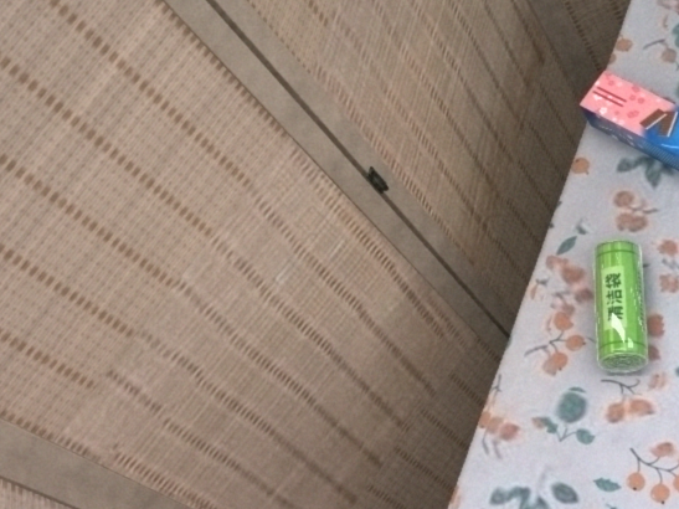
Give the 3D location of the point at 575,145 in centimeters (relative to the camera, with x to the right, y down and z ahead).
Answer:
(38.7, -17.9, 218.8)

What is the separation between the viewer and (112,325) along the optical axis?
1420 millimetres

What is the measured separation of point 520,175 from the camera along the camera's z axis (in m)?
2.004

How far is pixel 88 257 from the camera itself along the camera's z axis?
135.3 cm

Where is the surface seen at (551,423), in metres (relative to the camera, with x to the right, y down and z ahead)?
(0.235, 0.188, 1.473)

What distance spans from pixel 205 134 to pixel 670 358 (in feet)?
1.812

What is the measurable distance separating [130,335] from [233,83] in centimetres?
28.9

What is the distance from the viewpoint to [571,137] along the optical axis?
217.0 centimetres

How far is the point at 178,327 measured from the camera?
149.1cm

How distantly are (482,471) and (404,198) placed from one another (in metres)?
0.373

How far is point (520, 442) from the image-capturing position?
4.857ft

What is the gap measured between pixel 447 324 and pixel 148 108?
699 millimetres

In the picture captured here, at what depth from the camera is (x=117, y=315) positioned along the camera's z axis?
1418 millimetres

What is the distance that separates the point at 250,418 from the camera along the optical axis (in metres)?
1.661
